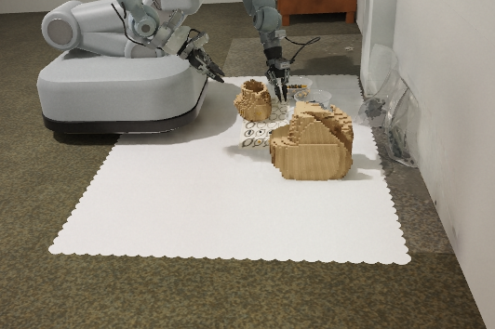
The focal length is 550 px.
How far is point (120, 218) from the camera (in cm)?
158.1
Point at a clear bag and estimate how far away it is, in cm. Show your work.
Pixel: (374, 110)
Edge pixels: (365, 126), (397, 71)
Size in the image = sqrt((397 - 365)^2 + (126 - 71)^2) = 64 px
Actual size: about 23.0 cm
Distance from the camera = focal length * actual size / size in the image = 550 * 23.0 / 64 = 197.7 cm
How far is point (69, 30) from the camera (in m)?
2.032
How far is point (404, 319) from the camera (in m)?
1.153
